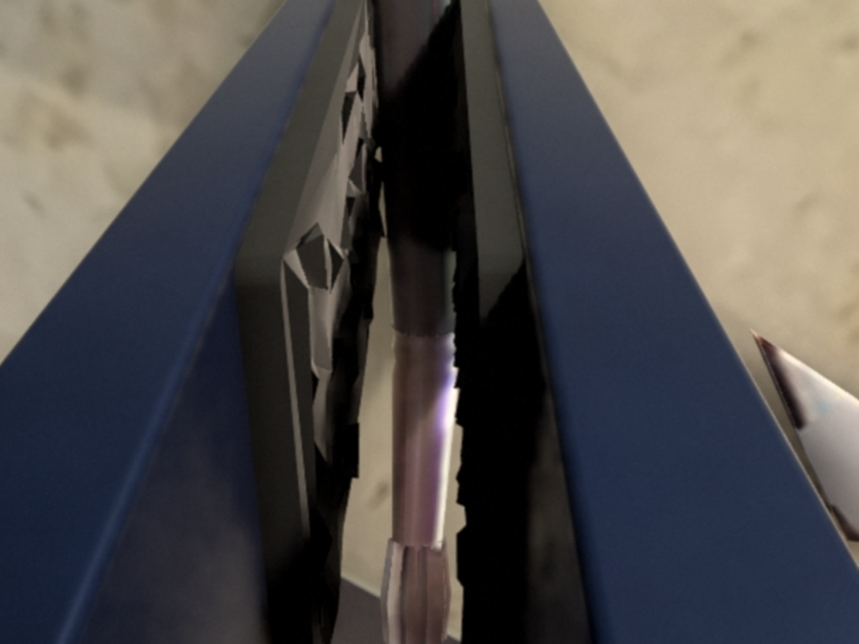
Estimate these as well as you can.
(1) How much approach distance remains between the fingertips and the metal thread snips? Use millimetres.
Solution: About 7 mm.
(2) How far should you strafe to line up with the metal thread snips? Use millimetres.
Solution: 48 mm to the right.
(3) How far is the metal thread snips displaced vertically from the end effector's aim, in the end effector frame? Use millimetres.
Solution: 42 mm down.
